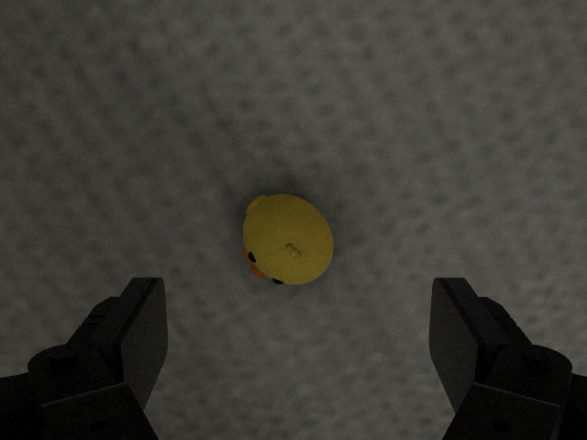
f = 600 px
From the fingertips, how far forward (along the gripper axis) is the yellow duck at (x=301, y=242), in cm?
Estimated 4.9 cm.
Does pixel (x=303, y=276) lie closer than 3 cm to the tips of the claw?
No
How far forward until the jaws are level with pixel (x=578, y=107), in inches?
Roughly 3.3 in.
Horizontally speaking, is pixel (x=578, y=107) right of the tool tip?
Yes
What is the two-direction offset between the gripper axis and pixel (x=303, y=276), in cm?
It's 0.2 cm right and 1.1 cm down in the gripper's frame.
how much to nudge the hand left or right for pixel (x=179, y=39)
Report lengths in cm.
Approximately 4.2 cm left.
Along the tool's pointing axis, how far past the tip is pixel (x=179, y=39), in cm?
Still 8.5 cm.
